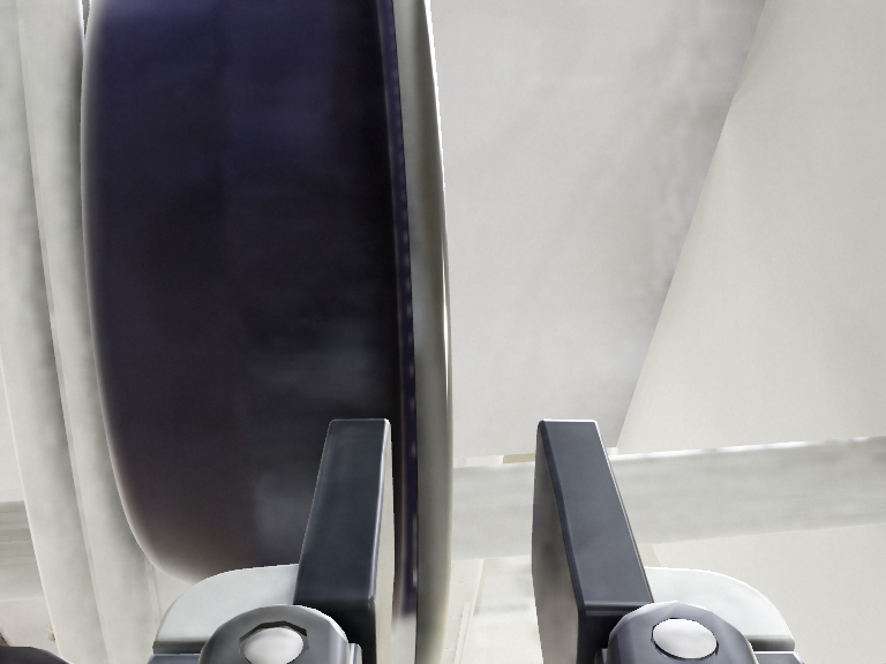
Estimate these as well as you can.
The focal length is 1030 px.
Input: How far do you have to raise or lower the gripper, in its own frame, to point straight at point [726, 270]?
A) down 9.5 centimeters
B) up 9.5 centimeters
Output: A)
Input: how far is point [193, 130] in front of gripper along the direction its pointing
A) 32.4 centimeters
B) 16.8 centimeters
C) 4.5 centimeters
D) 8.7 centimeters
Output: C)
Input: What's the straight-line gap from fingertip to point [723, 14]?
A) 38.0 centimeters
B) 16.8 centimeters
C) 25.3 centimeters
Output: A)
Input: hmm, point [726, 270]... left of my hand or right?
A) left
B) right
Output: B)
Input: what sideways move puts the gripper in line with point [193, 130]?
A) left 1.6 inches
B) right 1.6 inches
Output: A)
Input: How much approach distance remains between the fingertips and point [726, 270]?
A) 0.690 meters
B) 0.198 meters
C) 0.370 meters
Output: C)
